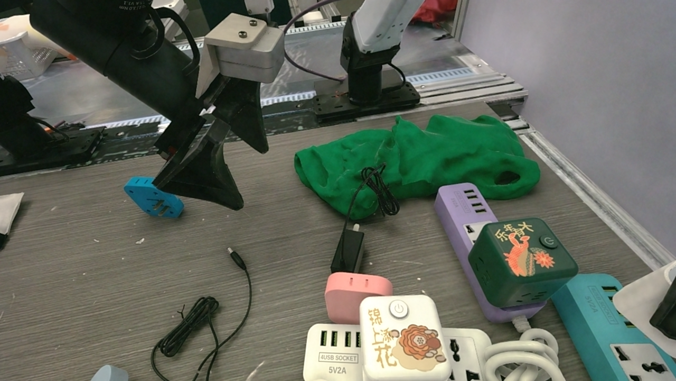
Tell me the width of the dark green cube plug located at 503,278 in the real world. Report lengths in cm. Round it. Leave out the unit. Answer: 8
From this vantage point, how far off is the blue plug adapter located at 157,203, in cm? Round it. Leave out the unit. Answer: 37
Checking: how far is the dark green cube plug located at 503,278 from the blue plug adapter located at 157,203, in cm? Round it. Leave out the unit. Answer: 40
